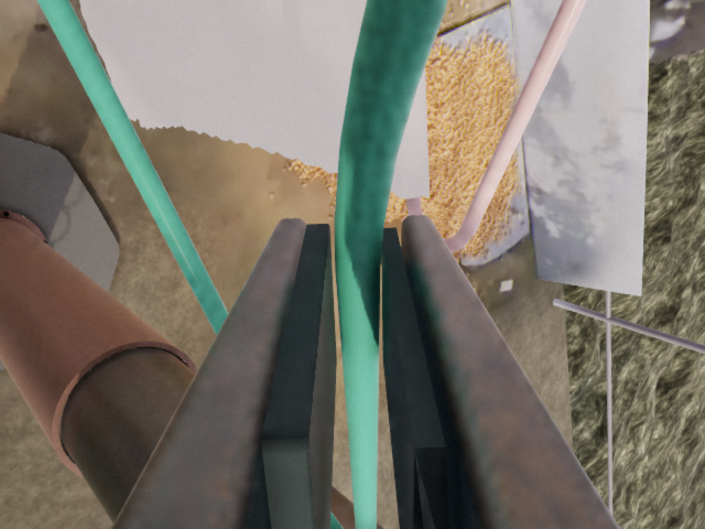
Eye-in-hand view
how much do we shift the wrist sideways to center the fingers on the pink plastic hanger located at 546,63
Report lengths in centimetres.

Right by 5.2 centimeters.

From the camera, how far is the pink plastic hanger located at 546,63? Report lengths in centimetres.

15.5 centimeters.

